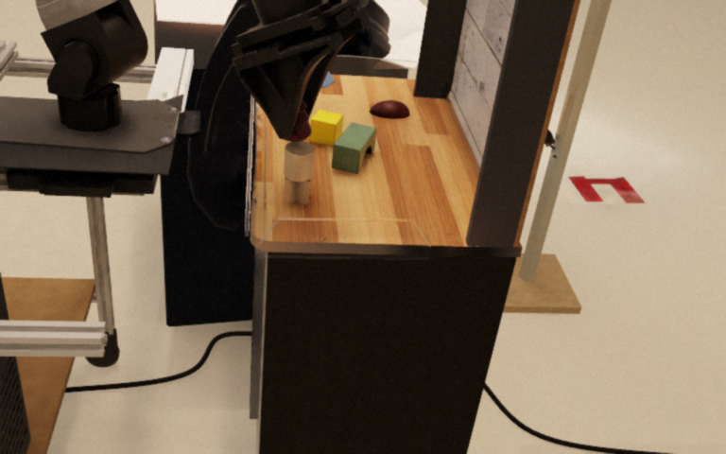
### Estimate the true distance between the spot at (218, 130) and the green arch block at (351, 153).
39.9 centimeters.

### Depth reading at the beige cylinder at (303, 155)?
74.5 centimeters.

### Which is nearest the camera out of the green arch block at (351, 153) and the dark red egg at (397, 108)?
The green arch block.

